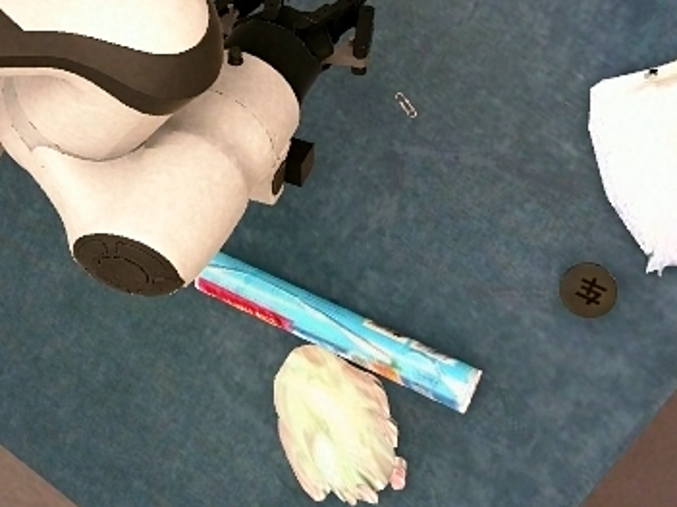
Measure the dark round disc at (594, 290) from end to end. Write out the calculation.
Real span ≈ 5.2 cm
Endpoints: (559, 290), (616, 290)
Span in pixels = 616 − 559 = 57 px
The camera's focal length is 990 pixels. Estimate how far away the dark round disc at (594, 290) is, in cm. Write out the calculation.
Depth = focal length × real span ÷ span in pixels = 990 × 5.2 ÷ 57 = 90.3 cm
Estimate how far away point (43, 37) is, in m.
0.514
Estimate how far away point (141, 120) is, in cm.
57.6
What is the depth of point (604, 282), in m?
0.923
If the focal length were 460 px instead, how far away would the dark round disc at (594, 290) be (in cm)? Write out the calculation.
Depth = focal length × real span ÷ span in pixels = 460 × 5.2 ÷ 57 = 42.0 cm
